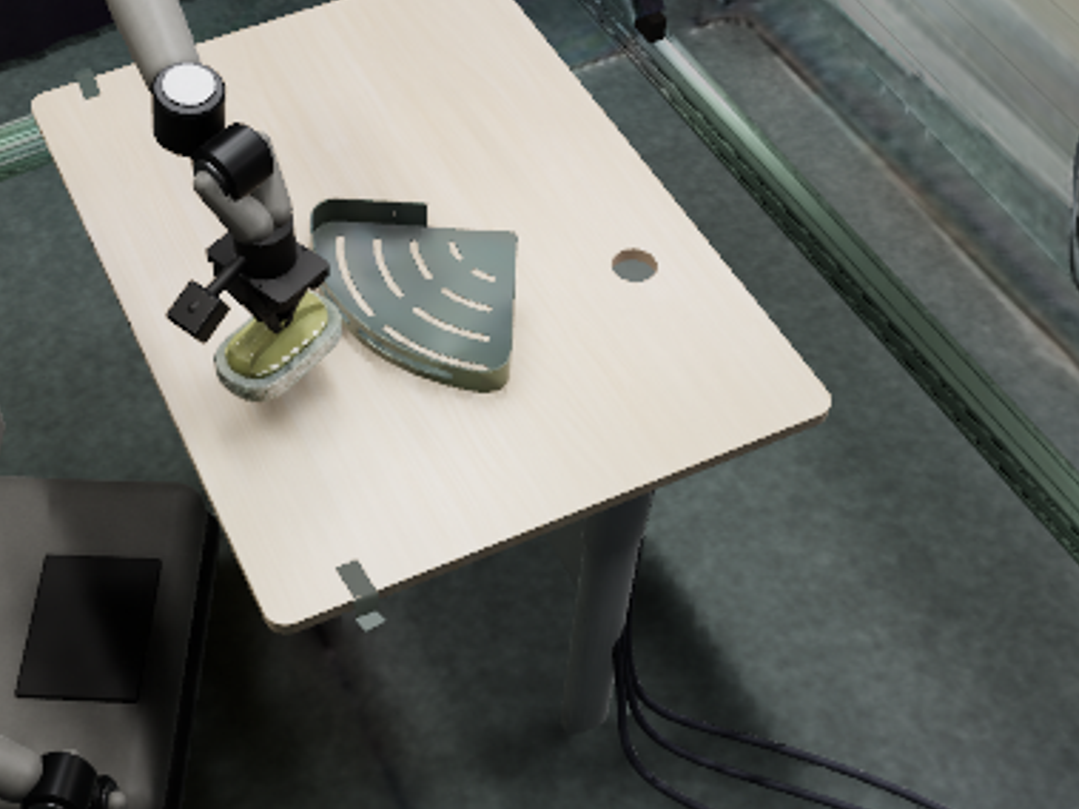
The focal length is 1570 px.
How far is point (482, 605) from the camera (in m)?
2.152
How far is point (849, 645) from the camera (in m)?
2.085
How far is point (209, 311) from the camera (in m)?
1.379
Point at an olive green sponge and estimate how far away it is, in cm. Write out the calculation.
Location: (249, 360)
Opposite edges: (225, 388), (333, 302)
Span in pixels = sqrt((333 - 225)^2 + (388 - 302)^2) = 138 px
Actual span ≈ 13.9 cm
Depth = focal length * actual span / span in pixels = 1570 * 13.9 / 138 = 158.1 cm
